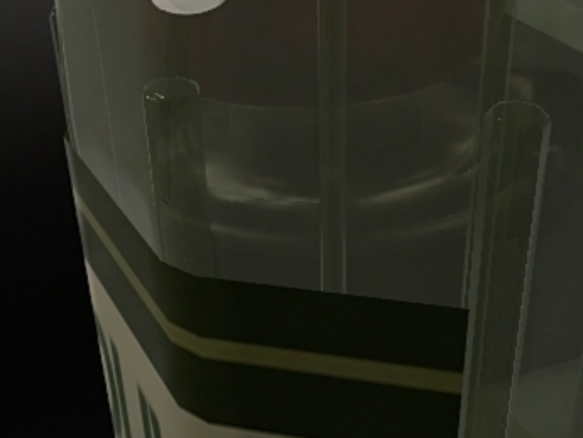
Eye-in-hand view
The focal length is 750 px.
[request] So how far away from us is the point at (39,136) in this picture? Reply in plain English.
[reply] The distance between the lens and the point at (39,136) is 0.391 metres.
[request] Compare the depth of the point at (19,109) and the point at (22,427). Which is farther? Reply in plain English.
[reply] Between the point at (19,109) and the point at (22,427), the object deeper in the scene is the point at (19,109).
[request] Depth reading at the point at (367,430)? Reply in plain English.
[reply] The camera is separated from the point at (367,430) by 0.045 metres.
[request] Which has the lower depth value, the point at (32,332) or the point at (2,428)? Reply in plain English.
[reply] Between the point at (32,332) and the point at (2,428), the one closer to the camera is the point at (2,428).
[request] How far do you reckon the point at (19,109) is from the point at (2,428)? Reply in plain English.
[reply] The Euclidean distance from the point at (19,109) to the point at (2,428) measures 0.238 metres.
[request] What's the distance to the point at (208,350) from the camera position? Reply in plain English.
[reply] The estimated depth of the point at (208,350) from the camera is 0.045 metres.
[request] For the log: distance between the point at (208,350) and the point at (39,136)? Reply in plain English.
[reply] Straight-line distance, the point at (208,350) to the point at (39,136): 0.371 metres.
